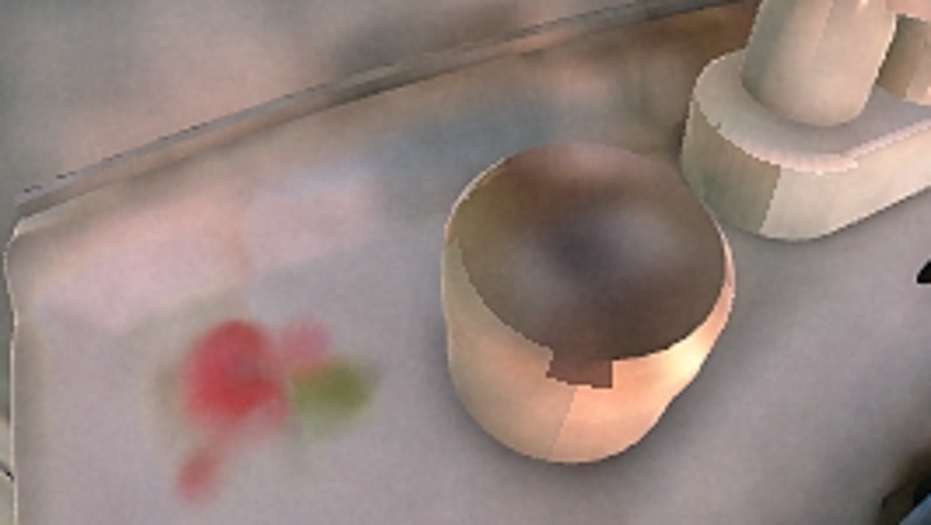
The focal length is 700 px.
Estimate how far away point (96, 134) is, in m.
0.171
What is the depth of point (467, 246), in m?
0.140
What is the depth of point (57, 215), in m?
0.170
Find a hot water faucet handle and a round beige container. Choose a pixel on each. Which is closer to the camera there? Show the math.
Hot water faucet handle: at (817, 64), depth ≈ 17.5 cm
Round beige container: at (614, 285), depth ≈ 13.4 cm
Comparison: 13.4 < 17.5
Closer: round beige container
